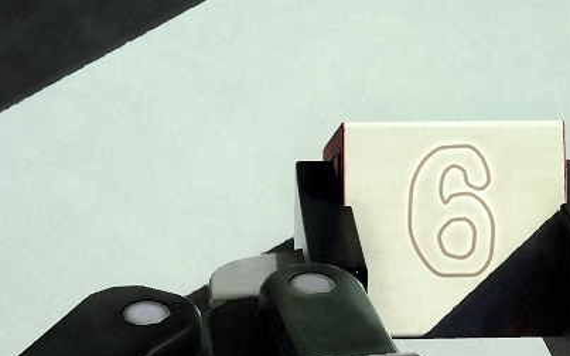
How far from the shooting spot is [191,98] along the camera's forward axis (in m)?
0.257

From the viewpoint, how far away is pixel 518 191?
0.507ft

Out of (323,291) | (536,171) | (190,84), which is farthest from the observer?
(190,84)

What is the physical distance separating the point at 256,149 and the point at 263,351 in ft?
0.442

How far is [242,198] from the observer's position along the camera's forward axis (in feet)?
0.838

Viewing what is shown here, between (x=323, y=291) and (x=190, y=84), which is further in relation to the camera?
(x=190, y=84)

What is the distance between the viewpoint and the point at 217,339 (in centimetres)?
12.6

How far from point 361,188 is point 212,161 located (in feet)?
0.348

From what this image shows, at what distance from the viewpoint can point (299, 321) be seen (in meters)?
0.119

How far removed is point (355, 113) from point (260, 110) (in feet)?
0.070

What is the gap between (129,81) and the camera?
0.257m

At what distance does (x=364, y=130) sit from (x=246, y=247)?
10.4 centimetres

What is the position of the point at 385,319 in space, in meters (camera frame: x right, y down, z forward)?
(0.013, 0.019, 0.152)

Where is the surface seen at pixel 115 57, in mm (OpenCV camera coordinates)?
(-38, -27, 258)

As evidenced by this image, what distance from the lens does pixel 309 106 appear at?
25.8cm

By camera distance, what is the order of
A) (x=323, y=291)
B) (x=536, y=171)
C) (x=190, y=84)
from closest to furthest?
(x=323, y=291), (x=536, y=171), (x=190, y=84)

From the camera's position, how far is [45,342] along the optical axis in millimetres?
115

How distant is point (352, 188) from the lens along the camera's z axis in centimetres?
15.3

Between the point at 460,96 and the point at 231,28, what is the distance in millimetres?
54

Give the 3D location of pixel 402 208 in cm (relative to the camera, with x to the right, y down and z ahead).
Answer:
(1.6, 0.4, 15.3)

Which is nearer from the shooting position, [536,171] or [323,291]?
[323,291]

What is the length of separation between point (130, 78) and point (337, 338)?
152mm
